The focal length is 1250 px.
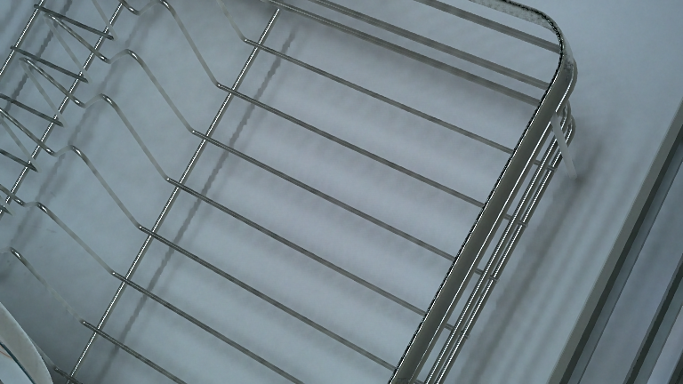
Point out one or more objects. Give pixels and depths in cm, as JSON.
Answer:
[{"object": "silver wire dish rack", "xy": [469, 250], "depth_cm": 51.3}]

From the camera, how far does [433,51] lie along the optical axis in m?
0.685

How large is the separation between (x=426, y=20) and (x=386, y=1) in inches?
1.18

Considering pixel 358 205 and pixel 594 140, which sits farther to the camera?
pixel 358 205

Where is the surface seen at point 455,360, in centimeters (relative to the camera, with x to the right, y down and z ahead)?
(5.7, 8.3, 61.9)

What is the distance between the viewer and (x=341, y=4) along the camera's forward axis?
2.371 ft

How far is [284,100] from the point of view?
0.717 metres

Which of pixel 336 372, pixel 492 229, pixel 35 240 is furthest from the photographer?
pixel 35 240

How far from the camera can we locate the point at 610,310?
24.71 inches

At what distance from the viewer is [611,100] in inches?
24.84

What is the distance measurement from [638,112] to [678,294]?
0.092 metres

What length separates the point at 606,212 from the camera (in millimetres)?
612

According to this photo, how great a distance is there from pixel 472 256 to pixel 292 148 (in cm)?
20.9

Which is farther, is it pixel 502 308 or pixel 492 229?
pixel 502 308

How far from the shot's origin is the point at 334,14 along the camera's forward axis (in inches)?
28.43

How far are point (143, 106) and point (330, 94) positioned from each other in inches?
4.98

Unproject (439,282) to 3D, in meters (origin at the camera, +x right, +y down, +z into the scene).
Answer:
(0.050, 0.046, 0.637)

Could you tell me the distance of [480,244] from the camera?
52.0cm
